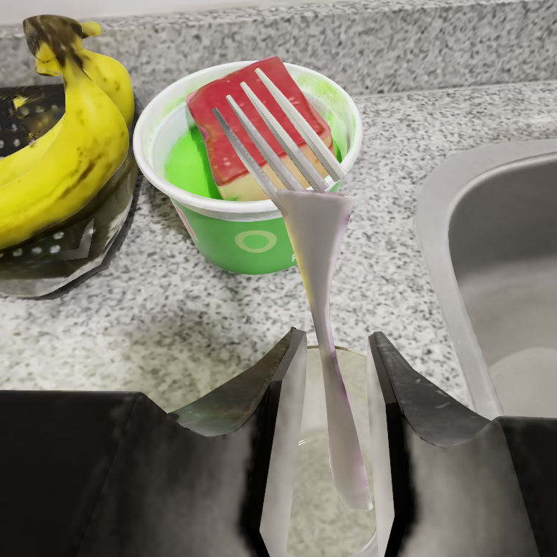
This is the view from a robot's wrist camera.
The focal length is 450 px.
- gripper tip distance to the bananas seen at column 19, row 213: 28.2 centimetres.
